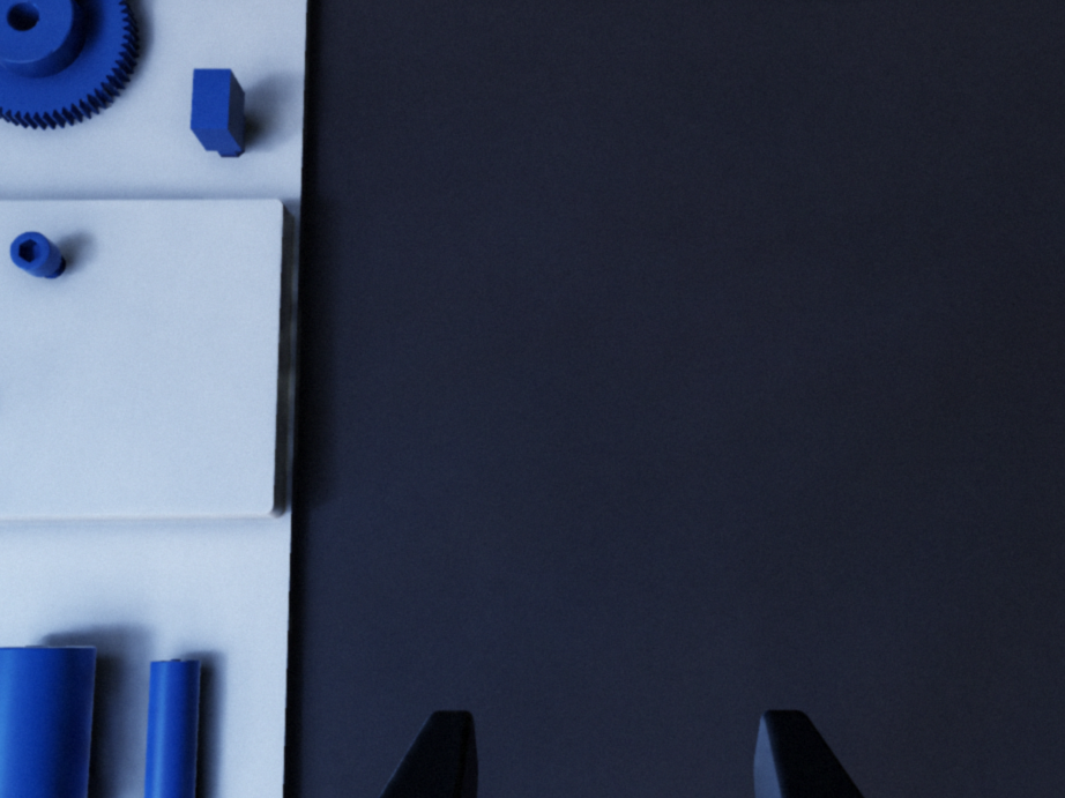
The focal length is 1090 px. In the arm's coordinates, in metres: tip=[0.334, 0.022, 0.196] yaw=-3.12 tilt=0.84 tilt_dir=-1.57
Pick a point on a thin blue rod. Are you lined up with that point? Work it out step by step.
Thin blue rod: pixel (176, 700)
Where the gripper would land if it went straight down: (579, 669)
Offset right in the image ≈ -0.124 m
Offset up in the image ≈ -0.008 m
Image right, in the arm's axes = (cos(yaw), sin(yaw)) = (cos(-3.12), sin(-3.12)) = (-1.000, -0.022)
Image up, in the arm's axes = (-sin(yaw), cos(yaw)) = (0.022, -1.000)
Move = offset right × image right + offset up × image up = -0.124 × (-1.000, -0.022) + (-0.008) × (0.022, -1.000) = (0.124, 0.011) m
New position = tip + move = (0.334, 0.022) + (0.124, 0.011) = (0.458, 0.033) m
Length of the move = √(0.124² + 0.011²) = 0.124 m
Lined up (within 0.02 m)? 0.124 ≥ 0.02, so no
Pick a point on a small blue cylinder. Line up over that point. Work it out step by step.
Small blue cylinder: pixel (44, 251)
Where the gripper would land if it went straight down: (579, 669)
Offset right in the image ≈ -0.167 m
Offset up in the image ≈ 0.131 m
Image right, in the arm's axes = (cos(yaw), sin(yaw)) = (cos(-3.12), sin(-3.12)) = (-1.000, -0.022)
Image up, in the arm's axes = (-sin(yaw), cos(yaw)) = (0.022, -1.000)
Move = offset right × image right + offset up × image up = -0.167 × (-1.000, -0.022) + 0.131 × (0.022, -1.000) = (0.170, -0.127) m
New position = tip + move = (0.334, 0.022) + (0.170, -0.127) = (0.504, -0.105) m
Length of the move = √(0.170² + (-0.127)²) = 0.212 m
Already lined up (within 0.02 m)? 0.212 ≥ 0.02, so no
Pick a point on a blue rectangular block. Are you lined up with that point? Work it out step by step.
Blue rectangular block: pixel (218, 116)
Where the gripper would land if it went straight down: (579, 669)
Offset right in the image ≈ -0.116 m
Offset up in the image ≈ 0.178 m
Image right, in the arm's axes = (cos(yaw), sin(yaw)) = (cos(-3.12), sin(-3.12)) = (-1.000, -0.022)
Image up, in the arm's axes = (-sin(yaw), cos(yaw)) = (0.022, -1.000)
Move = offset right × image right + offset up × image up = -0.116 × (-1.000, -0.022) + 0.178 × (0.022, -1.000) = (0.120, -0.175) m
New position = tip + move = (0.334, 0.022) + (0.120, -0.175) = (0.454, -0.153) m
Length of the move = √(0.120² + (-0.175)²) = 0.212 m
Lined up (within 0.02 m)? 0.212 ≥ 0.02, so no
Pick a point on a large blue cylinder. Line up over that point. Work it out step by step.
Large blue cylinder: pixel (20, 722)
Where the gripper would land if it went straight down: (579, 669)
Offset right in the image ≈ -0.162 m
Offset up in the image ≈ -0.013 m
Image right, in the arm's axes = (cos(yaw), sin(yaw)) = (cos(-3.12), sin(-3.12)) = (-1.000, -0.022)
Image up, in the arm's axes = (-sin(yaw), cos(yaw)) = (0.022, -1.000)
Move = offset right × image right + offset up × image up = -0.162 × (-1.000, -0.022) + (-0.013) × (0.022, -1.000) = (0.162, 0.017) m
New position = tip + move = (0.334, 0.022) + (0.162, 0.017) = (0.496, 0.039) m
Length of the move = √(0.162² + 0.017²) = 0.163 m
Already lined up (within 0.02 m)? 0.163 ≥ 0.02, so no
